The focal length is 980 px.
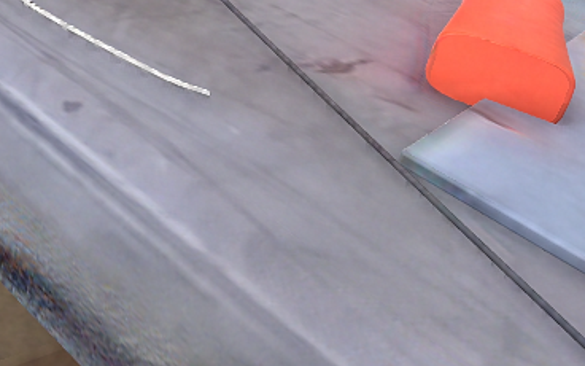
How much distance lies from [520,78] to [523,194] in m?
0.054

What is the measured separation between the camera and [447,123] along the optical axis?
0.257m

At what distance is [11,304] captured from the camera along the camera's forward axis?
0.632 metres

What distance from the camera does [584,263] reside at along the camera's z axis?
8.50 inches

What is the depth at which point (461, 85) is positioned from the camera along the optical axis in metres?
0.281

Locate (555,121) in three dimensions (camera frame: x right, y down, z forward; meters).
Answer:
(0.075, -0.017, 0.278)

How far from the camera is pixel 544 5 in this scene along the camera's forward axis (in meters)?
0.329

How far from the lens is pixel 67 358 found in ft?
2.066

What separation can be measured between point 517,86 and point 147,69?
106 millimetres

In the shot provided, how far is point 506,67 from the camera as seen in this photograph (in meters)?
0.275

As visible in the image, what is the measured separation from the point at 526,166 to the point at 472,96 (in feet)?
0.130

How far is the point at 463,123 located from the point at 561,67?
36mm

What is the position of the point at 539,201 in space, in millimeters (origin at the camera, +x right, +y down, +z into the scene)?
(59, 4, 233)

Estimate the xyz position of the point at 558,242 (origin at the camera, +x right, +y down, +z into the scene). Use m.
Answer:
(0.059, 0.013, 0.219)

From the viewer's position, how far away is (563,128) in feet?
0.911

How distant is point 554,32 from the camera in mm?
304
